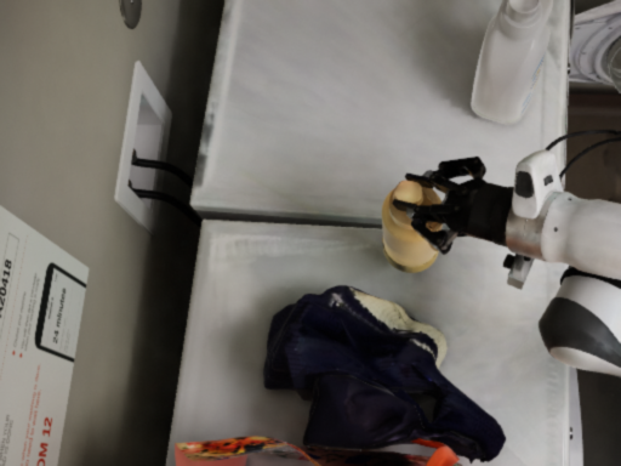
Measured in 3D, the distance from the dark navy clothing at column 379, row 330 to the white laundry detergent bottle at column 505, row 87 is 0.4 metres.
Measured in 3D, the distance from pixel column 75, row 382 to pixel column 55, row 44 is 0.5 metres.
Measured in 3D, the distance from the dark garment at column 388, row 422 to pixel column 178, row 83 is 1.0 metres.
